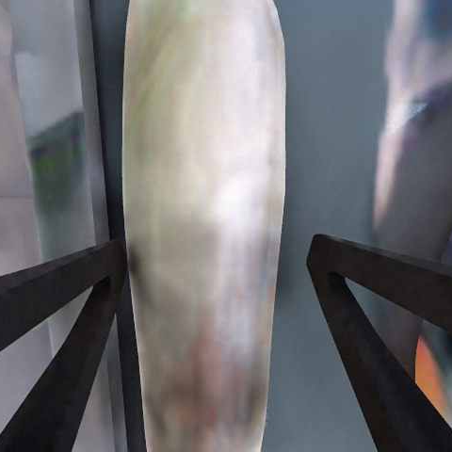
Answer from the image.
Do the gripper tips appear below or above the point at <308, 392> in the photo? The gripper tips appear above the point at <308, 392> in the photo.
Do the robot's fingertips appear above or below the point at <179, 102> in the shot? In the shot, the robot's fingertips are below the point at <179, 102>.
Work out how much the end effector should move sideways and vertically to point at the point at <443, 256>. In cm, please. Go 10.9 centimeters right and 1.2 centimeters down.
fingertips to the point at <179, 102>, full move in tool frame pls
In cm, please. Should be 1.2 centimeters left, 5.1 centimeters up and 0.8 centimeters forward.
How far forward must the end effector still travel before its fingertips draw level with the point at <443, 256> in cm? Looks like 1.2 centimeters.
